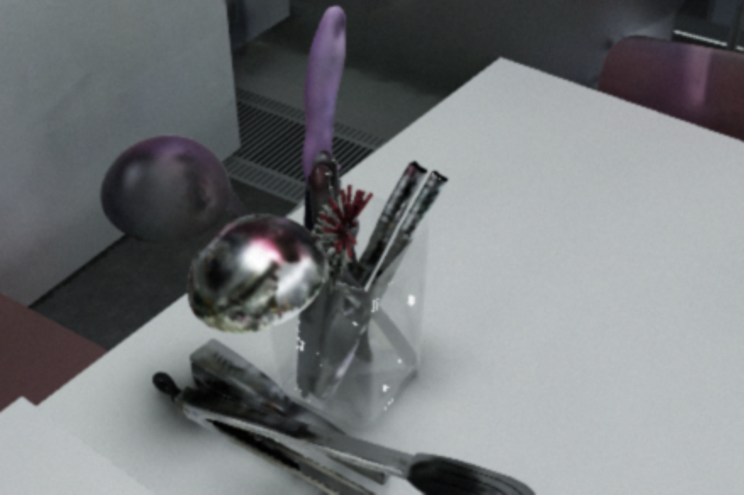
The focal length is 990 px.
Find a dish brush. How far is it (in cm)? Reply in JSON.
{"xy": [341, 219], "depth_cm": 68.3}
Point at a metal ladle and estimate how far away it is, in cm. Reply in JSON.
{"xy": [260, 272], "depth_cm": 58.2}
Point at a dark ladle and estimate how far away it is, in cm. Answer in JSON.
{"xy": [172, 182], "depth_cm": 66.7}
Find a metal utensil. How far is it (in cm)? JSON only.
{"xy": [385, 224], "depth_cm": 77.1}
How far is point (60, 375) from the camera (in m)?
1.23
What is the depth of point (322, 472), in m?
0.78
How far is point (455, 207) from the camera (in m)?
1.06
